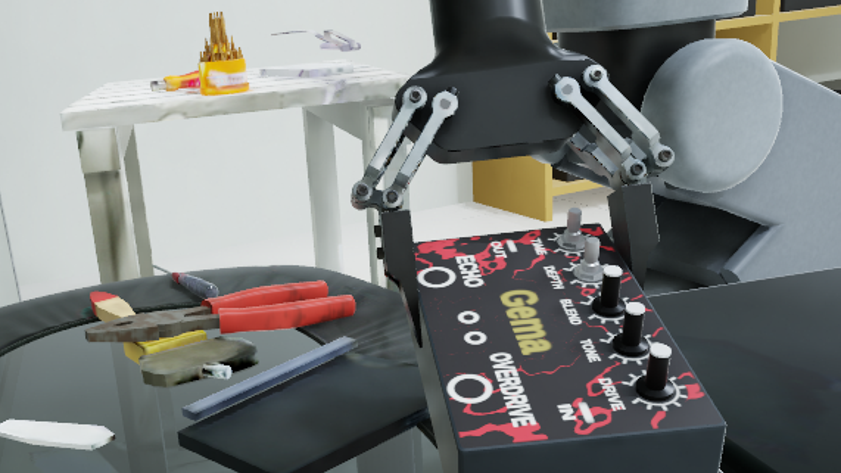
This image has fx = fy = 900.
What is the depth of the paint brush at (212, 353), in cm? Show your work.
Actual size ≈ 7.7 cm
Endpoints: (140, 365), (256, 347)
Apparent size = √((256 - 140)² + (365 - 347)²) = 117 px
Depth = focal length · actual size / apparent size = 900 · 7.7 / 117 = 59.2 cm
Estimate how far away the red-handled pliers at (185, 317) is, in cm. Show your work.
Actual size ≈ 19.2 cm
Endpoints: (85, 328), (353, 299)
Apparent size = √((353 - 85)² + (328 - 299)²) = 270 px
Depth = focal length · actual size / apparent size = 900 · 19.2 / 270 = 64.0 cm
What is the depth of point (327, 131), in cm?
136.4
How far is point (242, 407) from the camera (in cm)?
50.6
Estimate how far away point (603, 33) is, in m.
0.878
